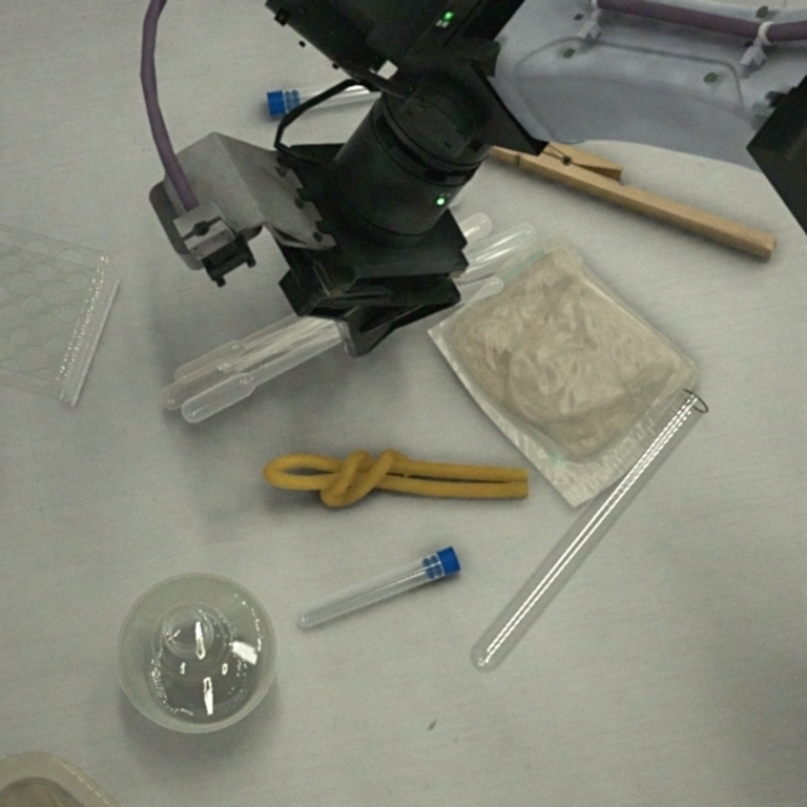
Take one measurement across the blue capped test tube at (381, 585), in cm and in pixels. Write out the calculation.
Actual size ≈ 7.7 cm
Edge pixels: (295, 619), (441, 563)
Apparent size = √((441 - 295)² + (619 - 563)²) = 156 px
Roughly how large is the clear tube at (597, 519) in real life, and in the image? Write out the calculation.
Actual size ≈ 17.9 cm
Edge pixels: (475, 670), (697, 396)
Apparent size = √((697 - 475)² + (670 - 396)²) = 353 px
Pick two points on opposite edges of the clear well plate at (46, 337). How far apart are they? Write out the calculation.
Actual size ≈ 8.0 cm
Edge pixels: (22, 390), (63, 240)
Apparent size = √((63 - 22)² + (390 - 240)²) = 156 px
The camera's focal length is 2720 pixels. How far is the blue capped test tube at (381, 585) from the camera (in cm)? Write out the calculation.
Depth = focal length · actual size / apparent size = 2720 · 7.7 / 156 = 134.3 cm
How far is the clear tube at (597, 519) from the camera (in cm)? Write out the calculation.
Depth = focal length · actual size / apparent size = 2720 · 17.9 / 353 = 137.9 cm
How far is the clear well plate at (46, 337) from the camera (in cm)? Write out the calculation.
Depth = focal length · actual size / apparent size = 2720 · 8.0 / 156 = 139.5 cm
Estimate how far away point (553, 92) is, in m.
1.110
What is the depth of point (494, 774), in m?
1.326
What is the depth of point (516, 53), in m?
1.112
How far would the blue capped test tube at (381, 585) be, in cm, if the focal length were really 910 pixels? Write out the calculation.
Depth = focal length · actual size / apparent size = 910 · 7.7 / 156 = 44.9 cm
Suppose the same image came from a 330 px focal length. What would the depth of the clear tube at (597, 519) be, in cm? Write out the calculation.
Depth = focal length · actual size / apparent size = 330 · 17.9 / 353 = 16.7 cm
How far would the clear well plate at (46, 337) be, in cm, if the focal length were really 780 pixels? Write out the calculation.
Depth = focal length · actual size / apparent size = 780 · 8.0 / 156 = 40.0 cm
